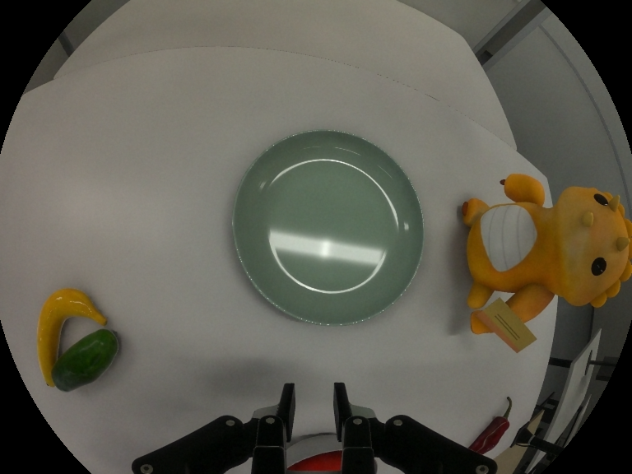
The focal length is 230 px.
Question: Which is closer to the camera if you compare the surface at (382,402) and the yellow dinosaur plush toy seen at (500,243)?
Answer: the yellow dinosaur plush toy seen at (500,243)

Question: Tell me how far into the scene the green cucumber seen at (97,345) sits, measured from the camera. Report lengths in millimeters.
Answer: 132 millimeters

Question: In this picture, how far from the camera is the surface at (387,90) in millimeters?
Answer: 293 millimeters

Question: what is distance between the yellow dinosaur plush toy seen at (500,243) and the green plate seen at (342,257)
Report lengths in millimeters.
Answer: 175 millimeters

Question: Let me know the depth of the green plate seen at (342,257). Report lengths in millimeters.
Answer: 229 millimeters

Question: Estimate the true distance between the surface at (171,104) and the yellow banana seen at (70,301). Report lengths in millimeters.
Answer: 274 millimeters

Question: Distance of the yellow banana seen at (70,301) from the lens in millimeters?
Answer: 133 millimeters

